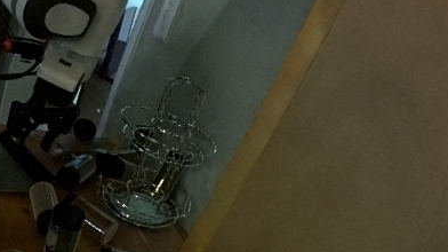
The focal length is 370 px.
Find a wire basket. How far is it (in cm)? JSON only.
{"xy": [146, 211], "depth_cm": 69.1}
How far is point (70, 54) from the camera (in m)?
0.538
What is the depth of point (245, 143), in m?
0.498
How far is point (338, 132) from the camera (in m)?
0.389
